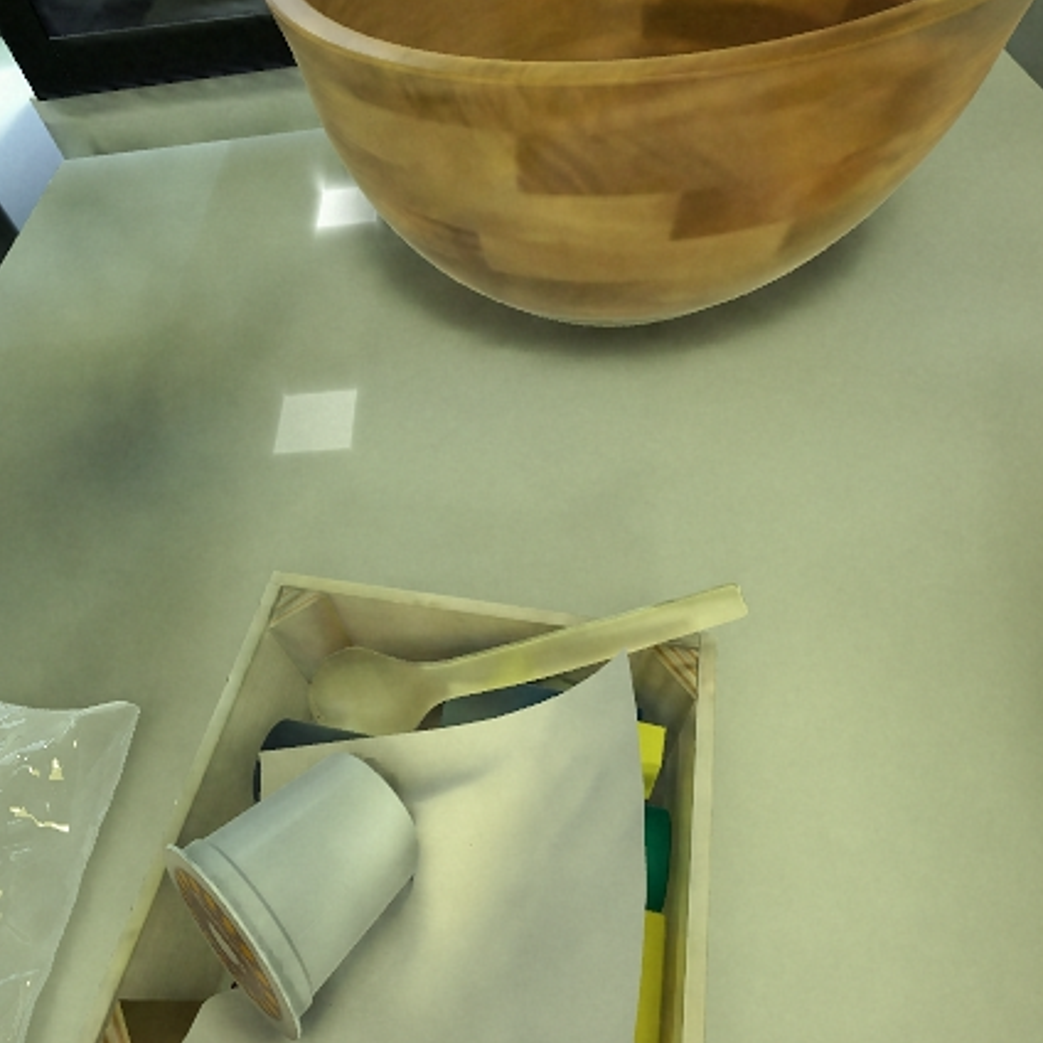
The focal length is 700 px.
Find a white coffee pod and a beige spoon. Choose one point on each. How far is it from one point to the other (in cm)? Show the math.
White coffee pod: pixel (303, 872), depth: about 15.2 cm
Beige spoon: pixel (392, 692), depth: about 23.9 cm
Offset in the image plane: about 2.2 cm
Depth offset = 23.9 - 15.2 = 8.7 cm
Total distance = sqrt(offset in the image plane^2 + depth offset^2) = sqrt(2.2^2 + 8.7^2) = 9.0 cm
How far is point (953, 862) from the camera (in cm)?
20.7
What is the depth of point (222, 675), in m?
0.269
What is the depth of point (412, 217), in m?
0.278
